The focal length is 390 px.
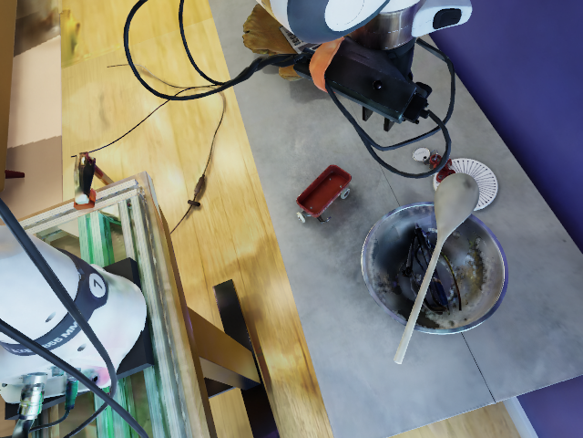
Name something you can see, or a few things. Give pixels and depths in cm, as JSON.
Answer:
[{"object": "long wooden spoon", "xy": [454, 202], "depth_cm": 58.8}, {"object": "red wagon", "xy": [325, 191], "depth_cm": 69.3}, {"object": "white key tag", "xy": [424, 154], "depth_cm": 72.0}, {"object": "black sunglasses", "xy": [414, 285], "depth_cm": 58.1}]

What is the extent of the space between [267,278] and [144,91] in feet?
4.062

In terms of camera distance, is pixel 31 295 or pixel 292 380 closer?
pixel 31 295

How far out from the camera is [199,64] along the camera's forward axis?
6.774 feet

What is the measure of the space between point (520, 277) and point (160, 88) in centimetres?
190.5

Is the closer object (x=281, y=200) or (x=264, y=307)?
(x=281, y=200)

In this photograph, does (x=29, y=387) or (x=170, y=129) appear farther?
(x=170, y=129)

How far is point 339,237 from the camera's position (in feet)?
2.219

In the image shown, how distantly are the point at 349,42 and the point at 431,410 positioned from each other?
0.486 metres

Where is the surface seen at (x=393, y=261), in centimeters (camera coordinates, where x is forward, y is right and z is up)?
(63.6, 16.5, -6.8)

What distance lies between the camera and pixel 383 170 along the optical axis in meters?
0.725

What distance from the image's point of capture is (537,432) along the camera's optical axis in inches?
41.31

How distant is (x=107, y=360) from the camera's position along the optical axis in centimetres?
32.8

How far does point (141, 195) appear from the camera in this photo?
726 mm

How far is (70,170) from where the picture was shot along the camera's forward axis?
6.099ft

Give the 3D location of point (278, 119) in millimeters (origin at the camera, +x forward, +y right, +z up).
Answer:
(817, -27, 205)

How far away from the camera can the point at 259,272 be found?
148.3cm

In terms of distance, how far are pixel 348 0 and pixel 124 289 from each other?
46.1 cm
